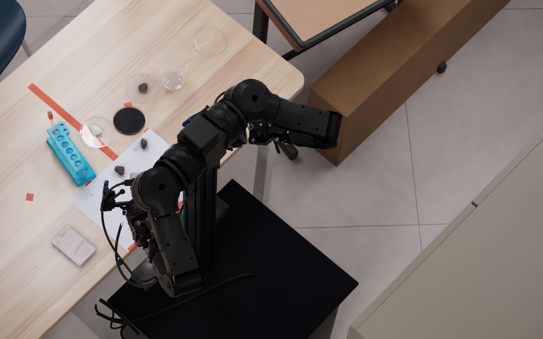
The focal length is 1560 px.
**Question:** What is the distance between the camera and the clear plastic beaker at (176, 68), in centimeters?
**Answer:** 425

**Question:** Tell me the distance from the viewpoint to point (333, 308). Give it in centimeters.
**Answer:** 421

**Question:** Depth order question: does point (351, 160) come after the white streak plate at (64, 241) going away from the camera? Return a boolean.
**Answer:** True

